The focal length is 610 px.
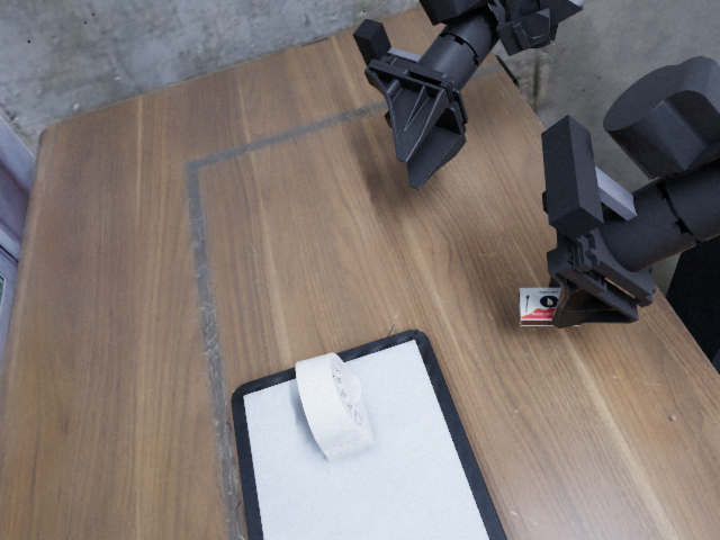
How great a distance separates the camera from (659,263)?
5.418 ft

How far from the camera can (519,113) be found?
32.78 inches

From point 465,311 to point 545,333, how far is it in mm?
86

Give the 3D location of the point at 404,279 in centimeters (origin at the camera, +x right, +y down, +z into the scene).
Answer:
(5.1, 1.1, 69.9)

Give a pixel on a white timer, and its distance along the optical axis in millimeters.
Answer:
[345,434], 539 millimeters

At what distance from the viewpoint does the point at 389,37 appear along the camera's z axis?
1.004m

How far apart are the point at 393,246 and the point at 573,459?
12.25 inches

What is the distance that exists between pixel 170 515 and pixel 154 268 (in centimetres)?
32.4

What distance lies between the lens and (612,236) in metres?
0.460

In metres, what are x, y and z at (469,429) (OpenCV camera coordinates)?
(0.104, 0.151, 0.578)

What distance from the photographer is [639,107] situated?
1.298ft

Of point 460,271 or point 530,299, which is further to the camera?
point 460,271

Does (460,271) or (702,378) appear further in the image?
(460,271)

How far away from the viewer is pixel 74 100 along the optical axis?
3.380ft

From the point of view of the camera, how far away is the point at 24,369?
72.6cm

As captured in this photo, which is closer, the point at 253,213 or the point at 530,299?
the point at 530,299

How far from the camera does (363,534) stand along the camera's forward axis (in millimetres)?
529

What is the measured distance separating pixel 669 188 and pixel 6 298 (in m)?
0.782
